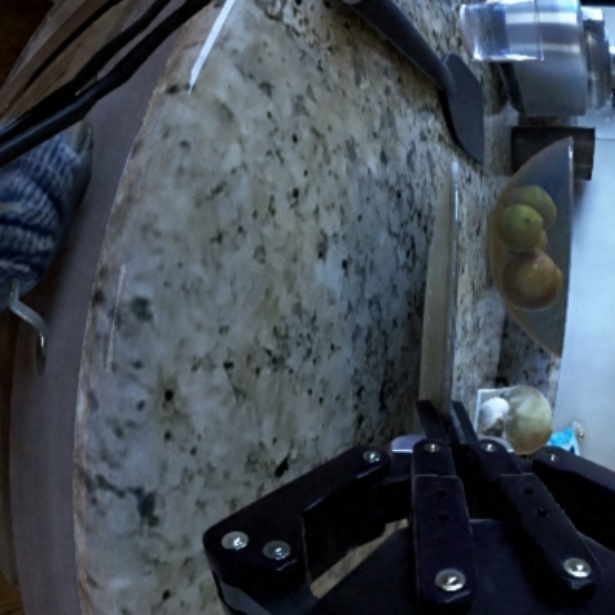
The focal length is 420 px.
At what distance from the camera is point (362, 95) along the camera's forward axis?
199mm

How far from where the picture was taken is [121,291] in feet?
0.365

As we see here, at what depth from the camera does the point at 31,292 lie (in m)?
0.224

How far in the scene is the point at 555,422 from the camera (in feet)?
1.891

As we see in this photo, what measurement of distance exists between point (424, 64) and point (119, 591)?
1.022 ft

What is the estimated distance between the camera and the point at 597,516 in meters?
0.086

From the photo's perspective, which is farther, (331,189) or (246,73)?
(331,189)

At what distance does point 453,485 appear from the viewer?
8.9 centimetres

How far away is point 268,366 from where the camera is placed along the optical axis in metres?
0.156

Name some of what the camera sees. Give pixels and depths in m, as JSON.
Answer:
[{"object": "black spatula", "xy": [462, 116], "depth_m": 0.337}]

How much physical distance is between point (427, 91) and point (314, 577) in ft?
0.993

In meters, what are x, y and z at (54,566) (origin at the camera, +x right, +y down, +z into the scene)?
(-0.142, 0.128, 0.169)

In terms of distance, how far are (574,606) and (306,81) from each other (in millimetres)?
191

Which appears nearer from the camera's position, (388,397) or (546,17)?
(388,397)

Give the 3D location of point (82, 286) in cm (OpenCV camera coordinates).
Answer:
(-10.4, -1.3, 17.9)

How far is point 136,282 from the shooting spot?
0.368 ft

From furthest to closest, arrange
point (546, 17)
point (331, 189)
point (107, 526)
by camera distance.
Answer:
point (546, 17) → point (331, 189) → point (107, 526)

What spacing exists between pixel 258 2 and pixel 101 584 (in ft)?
0.661
